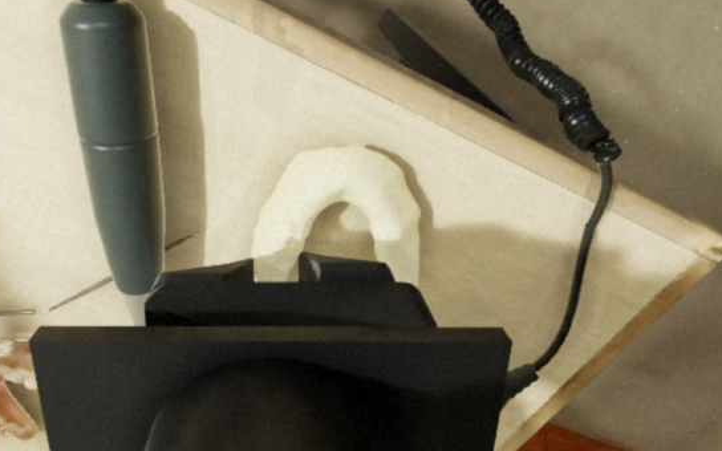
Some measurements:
Distance from camera to pixel (134, 120) minus distance to pixel (263, 307): what is it? (Unit: cm) Reply in plain English. Subtracting the depth of pixel (263, 307) from that of pixel (134, 120) gives 3.4 centimeters.
closest to cam between pixel (166, 349) and the grey dental drill handpiece near (105, 76)? Reply in plain English. In the comparison between pixel (166, 349) and the grey dental drill handpiece near (105, 76), the closer to the camera is pixel (166, 349).
Find the depth of pixel (493, 352). (Unit: cm) Reply in plain English. The distance from the camera to pixel (493, 352) comes out to 11.9 centimeters.
Need depth of pixel (422, 338) from the camera. (Unit: cm) Reply in plain English. From the viewpoint of this photo, pixel (422, 338) is 11.7 centimeters away.
Estimate how far from the lens pixel (220, 385) is. (Unit: cm) Reply in plain English. The distance from the camera to pixel (220, 385) is 10.5 centimeters.
What distance separates pixel (263, 224) from the camera? (Unit: cm) Reply in plain English. The range from the camera to pixel (263, 224) is 20.6 centimeters.
What's the straight distance from the grey dental drill handpiece near (105, 76) over to pixel (493, 352)? (Unit: cm) Reply in plain English. The grey dental drill handpiece near (105, 76) and pixel (493, 352) are 13.2 centimeters apart.
